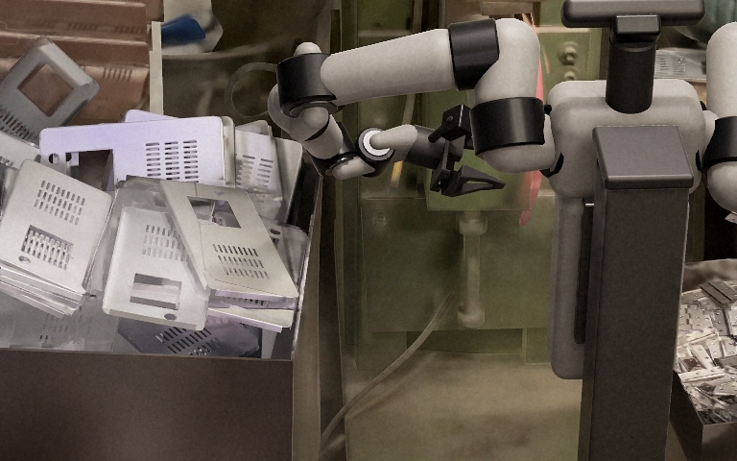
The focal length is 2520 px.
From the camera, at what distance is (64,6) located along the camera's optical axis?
379.3 centimetres

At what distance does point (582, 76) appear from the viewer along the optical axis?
4.309 metres

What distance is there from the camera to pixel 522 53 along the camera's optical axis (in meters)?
3.220

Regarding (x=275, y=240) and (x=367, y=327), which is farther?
(x=367, y=327)

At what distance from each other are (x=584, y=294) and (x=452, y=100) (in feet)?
3.125

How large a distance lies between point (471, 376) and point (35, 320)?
1.285 metres

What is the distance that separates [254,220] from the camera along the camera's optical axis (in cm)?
368.2

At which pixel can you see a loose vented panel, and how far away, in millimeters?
(97, 203), 3666 millimeters

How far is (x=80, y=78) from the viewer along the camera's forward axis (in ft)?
12.516

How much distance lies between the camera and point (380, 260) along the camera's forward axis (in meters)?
4.480

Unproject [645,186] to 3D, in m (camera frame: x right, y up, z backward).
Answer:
(0.338, 0.053, -3.076)

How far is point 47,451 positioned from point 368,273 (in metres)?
1.093

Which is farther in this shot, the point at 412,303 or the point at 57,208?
the point at 412,303

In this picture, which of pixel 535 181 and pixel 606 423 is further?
pixel 535 181

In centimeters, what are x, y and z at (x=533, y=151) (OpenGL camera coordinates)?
(21.0, 10.1, -321.4)

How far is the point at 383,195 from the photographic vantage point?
4413mm

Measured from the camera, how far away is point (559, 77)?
4309 millimetres

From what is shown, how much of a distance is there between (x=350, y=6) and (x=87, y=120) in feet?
1.925
